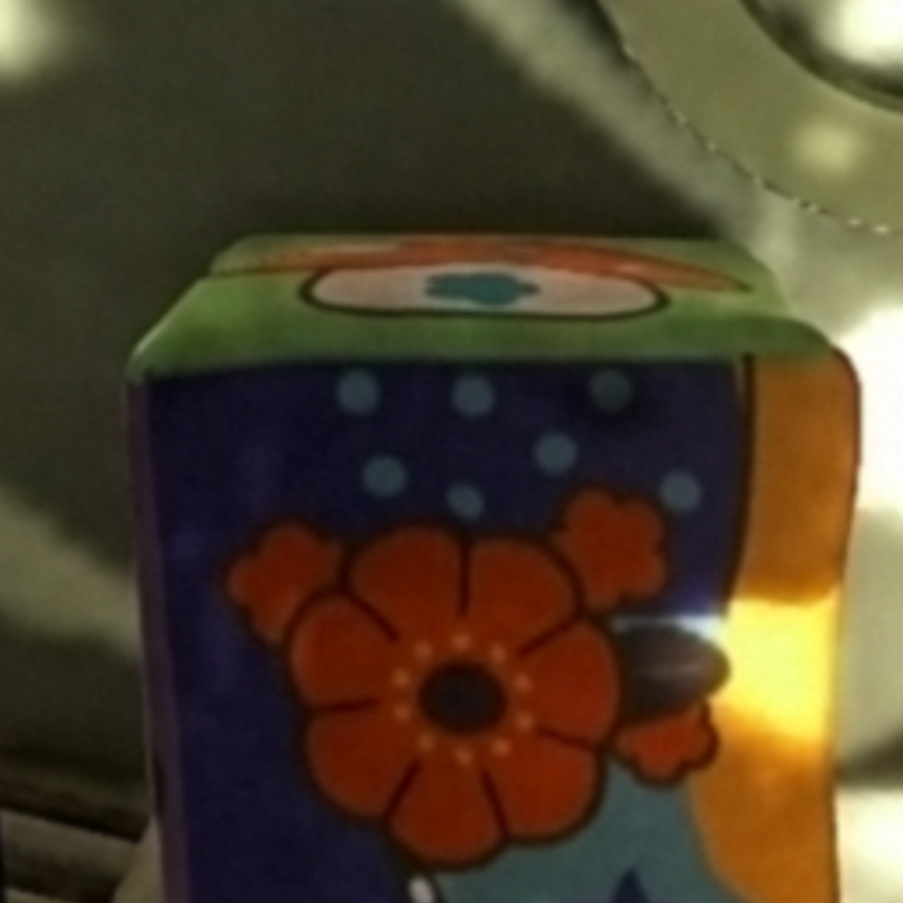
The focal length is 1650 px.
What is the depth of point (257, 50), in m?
0.24
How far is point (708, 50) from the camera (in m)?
0.23
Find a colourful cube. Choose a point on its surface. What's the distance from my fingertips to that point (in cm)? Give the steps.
Where the fingertips would meet: pixel (519, 744), depth ≈ 15.0 cm
Colourful cube: pixel (372, 733), depth ≈ 18.7 cm
Ahead = object depth - fingertip depth = 18.7 - 15.0 = 3.7 cm
Right of the fingertips ≈ -1.7 cm
Down from the fingertips ≈ 0.6 cm
Straight-line distance = √(ahead² + right² + down²) = √(3.7² + (-1.7)² + 0.6²) = 4.1 cm
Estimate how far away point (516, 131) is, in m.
0.25
